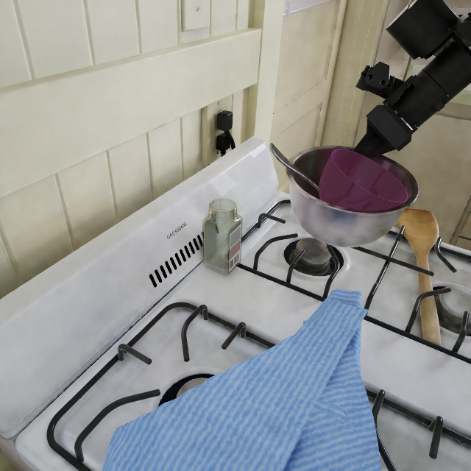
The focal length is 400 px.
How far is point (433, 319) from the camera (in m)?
0.563
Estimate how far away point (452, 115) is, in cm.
157.5
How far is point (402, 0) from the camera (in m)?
1.704
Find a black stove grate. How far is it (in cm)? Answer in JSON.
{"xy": [69, 458], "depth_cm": 38.2}
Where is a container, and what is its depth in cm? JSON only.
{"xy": [227, 249], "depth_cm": 56.6}
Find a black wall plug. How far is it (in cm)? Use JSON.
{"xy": [227, 116], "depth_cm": 72.6}
